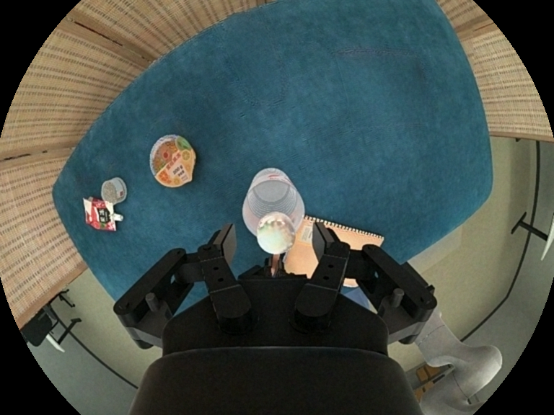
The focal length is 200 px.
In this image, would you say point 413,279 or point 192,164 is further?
point 192,164

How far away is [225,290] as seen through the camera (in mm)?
65

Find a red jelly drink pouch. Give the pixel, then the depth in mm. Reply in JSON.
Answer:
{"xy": [100, 220], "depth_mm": 359}

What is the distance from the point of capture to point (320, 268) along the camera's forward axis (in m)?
0.08

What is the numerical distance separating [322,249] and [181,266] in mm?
87

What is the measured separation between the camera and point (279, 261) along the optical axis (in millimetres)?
378

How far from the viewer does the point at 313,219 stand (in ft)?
1.27

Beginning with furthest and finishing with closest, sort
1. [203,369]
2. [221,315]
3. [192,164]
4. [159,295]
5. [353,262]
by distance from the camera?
[192,164], [353,262], [159,295], [221,315], [203,369]

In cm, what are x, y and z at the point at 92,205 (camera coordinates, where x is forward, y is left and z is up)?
(34.2, 46.5, 0.5)

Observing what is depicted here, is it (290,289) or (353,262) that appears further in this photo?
(353,262)

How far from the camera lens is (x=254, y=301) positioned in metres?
0.07

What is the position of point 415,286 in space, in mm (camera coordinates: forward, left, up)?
(68, -61, -35)

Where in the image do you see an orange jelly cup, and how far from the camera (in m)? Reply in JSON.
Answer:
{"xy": [179, 161], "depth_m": 0.297}

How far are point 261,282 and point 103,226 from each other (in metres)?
0.53

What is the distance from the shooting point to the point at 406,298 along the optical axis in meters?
0.06

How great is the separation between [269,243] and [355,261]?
74 mm

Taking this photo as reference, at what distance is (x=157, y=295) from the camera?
7.4 centimetres

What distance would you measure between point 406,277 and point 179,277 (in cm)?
12.2

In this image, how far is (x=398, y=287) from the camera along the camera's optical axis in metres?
0.07
